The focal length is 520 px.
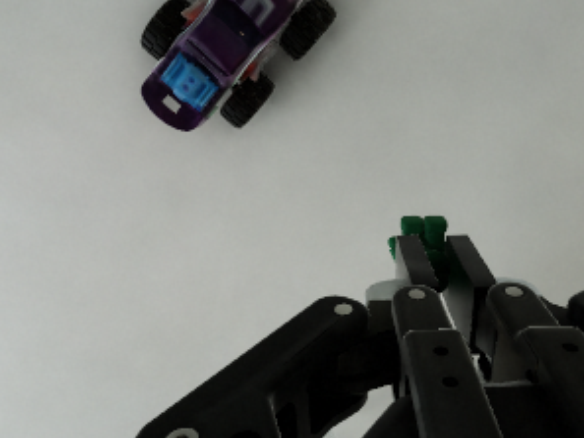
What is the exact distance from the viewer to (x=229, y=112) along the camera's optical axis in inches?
9.57

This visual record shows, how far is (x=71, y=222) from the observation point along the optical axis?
0.976 feet

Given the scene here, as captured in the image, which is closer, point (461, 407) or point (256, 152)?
point (461, 407)

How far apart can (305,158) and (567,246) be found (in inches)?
6.24

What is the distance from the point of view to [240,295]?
30.8 centimetres

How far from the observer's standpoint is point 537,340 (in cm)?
9.2

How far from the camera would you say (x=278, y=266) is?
0.299 meters

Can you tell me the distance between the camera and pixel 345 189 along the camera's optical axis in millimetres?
278

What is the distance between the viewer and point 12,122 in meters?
0.279

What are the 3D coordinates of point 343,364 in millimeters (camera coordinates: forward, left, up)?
(113, -12, -33)

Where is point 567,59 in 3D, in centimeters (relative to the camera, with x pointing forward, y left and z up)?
(24.4, -13.5, 7.7)

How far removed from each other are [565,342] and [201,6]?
18.9 cm

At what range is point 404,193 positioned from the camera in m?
0.276

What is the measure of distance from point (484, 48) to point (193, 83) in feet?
0.441

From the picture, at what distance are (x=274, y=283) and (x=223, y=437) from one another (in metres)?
0.222
